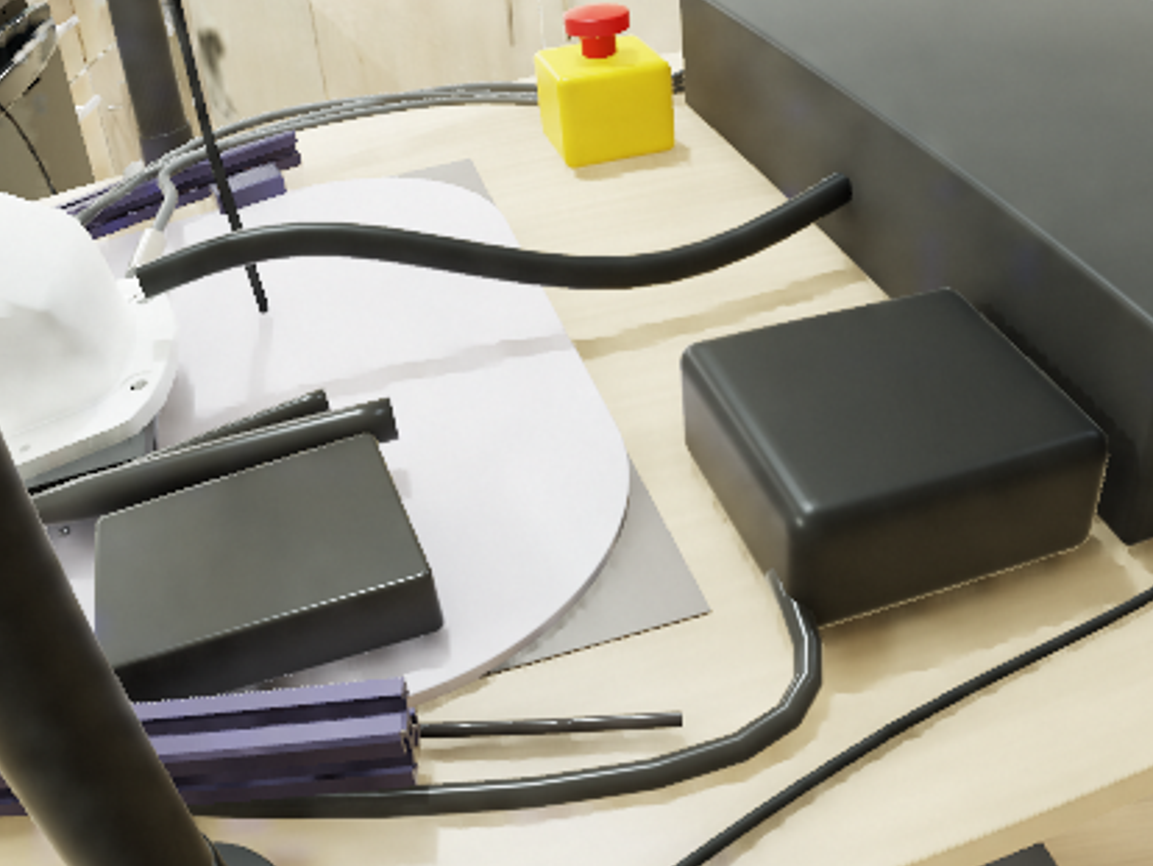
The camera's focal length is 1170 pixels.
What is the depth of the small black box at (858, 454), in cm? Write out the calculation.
Actual size: about 12.9 cm
Edge pixels: (716, 498), (1063, 391)
Size in the image = sqrt((1063 - 716)^2 + (498 - 391)^2) = 363 px
Depth = focal length * actual size / size in the image = 1170 * 12.9 / 363 = 41.6 cm
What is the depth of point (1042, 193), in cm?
42.5
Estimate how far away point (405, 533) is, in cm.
38.5
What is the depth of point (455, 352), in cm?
51.9
